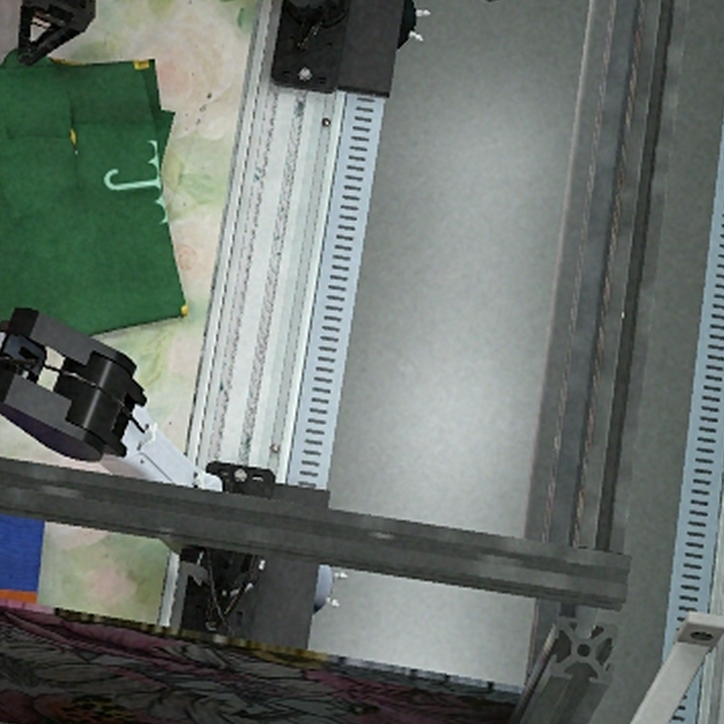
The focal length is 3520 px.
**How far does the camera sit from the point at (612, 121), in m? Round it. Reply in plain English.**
About 2.5 m from the camera.

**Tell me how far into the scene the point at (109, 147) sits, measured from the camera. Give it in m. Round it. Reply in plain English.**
The depth is 3.6 m.

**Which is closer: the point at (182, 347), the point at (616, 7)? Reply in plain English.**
The point at (616, 7) is nearer the lens.

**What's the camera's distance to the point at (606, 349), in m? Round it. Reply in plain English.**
Roughly 2.3 m.

